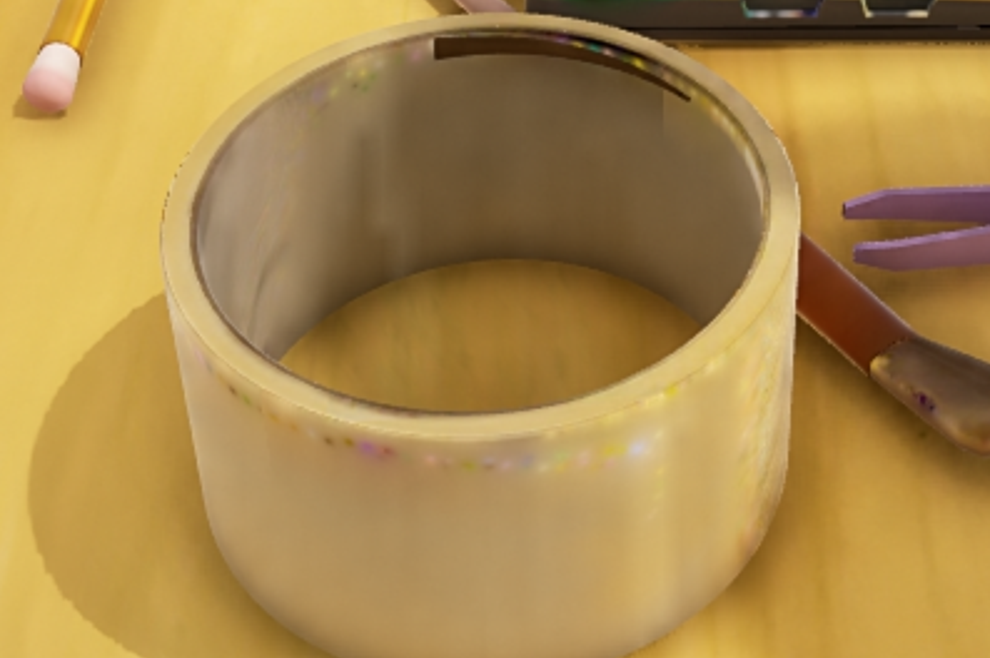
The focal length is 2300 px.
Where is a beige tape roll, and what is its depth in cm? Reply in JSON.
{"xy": [422, 529], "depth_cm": 29.8}
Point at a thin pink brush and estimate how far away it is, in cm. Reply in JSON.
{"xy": [58, 53], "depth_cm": 40.4}
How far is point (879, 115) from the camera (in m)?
0.418
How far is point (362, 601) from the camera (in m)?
0.310
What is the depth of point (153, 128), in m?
0.403
